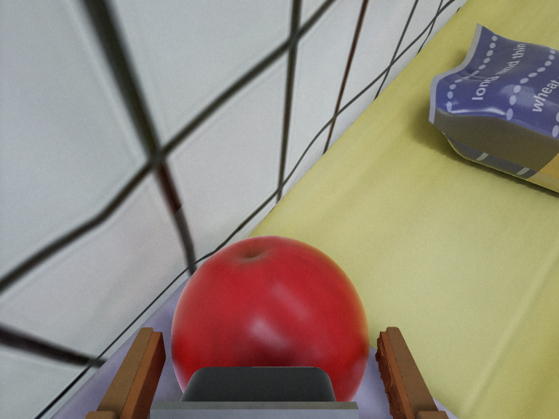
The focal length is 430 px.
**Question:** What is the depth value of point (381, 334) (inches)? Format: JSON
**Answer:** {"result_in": 6}

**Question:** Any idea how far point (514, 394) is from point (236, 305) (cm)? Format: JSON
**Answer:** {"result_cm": 14}

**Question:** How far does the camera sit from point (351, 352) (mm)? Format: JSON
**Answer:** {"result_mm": 130}

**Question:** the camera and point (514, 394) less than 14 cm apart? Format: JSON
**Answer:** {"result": false}

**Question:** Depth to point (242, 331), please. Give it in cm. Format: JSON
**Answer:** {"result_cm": 12}

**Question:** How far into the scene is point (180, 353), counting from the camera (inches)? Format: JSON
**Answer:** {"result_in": 5}

